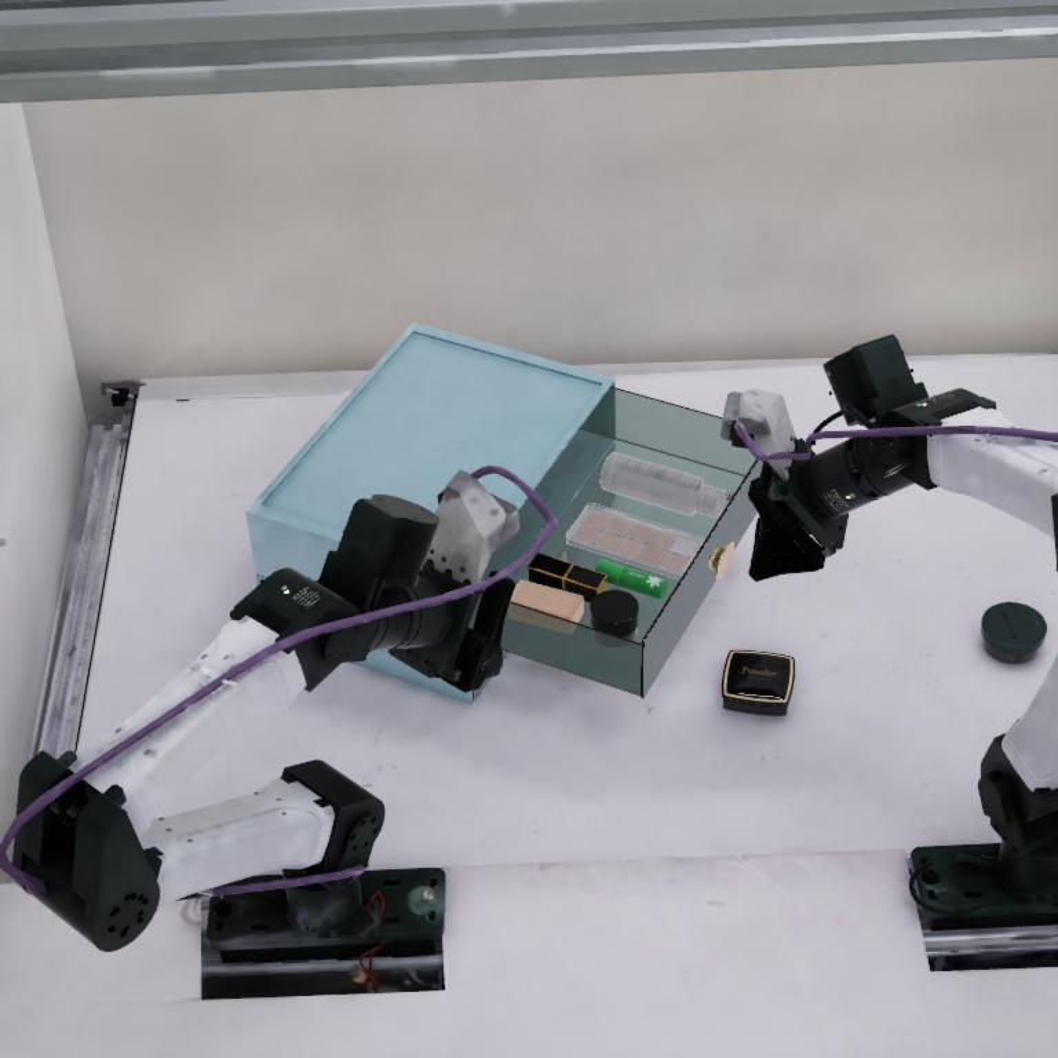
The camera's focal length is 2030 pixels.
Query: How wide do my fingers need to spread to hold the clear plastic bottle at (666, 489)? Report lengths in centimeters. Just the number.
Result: 4
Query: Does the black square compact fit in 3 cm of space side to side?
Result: No.
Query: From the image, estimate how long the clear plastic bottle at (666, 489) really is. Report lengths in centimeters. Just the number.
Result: 10
